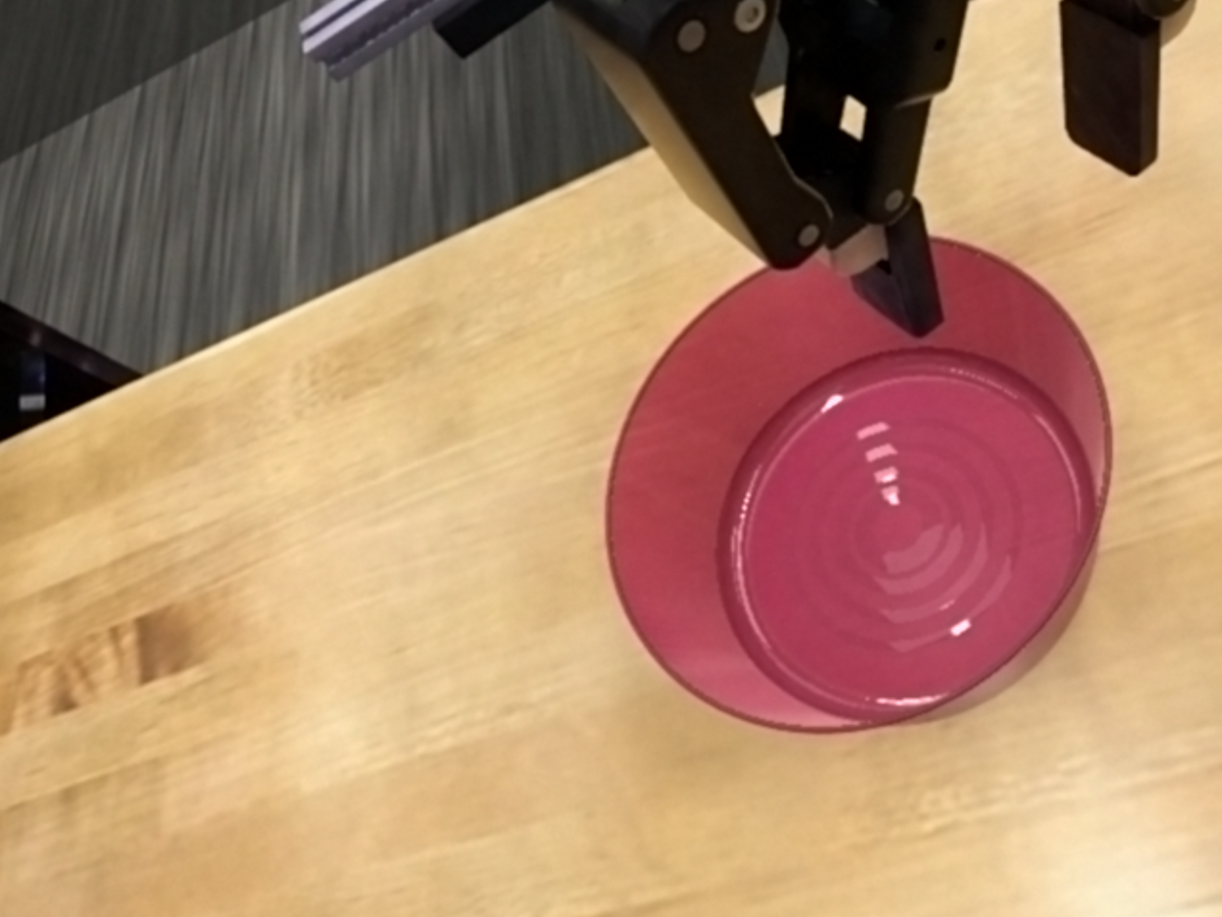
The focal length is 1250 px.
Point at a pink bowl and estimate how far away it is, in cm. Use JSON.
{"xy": [865, 616], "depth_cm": 30.7}
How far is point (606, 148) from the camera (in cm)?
193.8
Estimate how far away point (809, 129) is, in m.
0.223
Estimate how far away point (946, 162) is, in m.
0.359
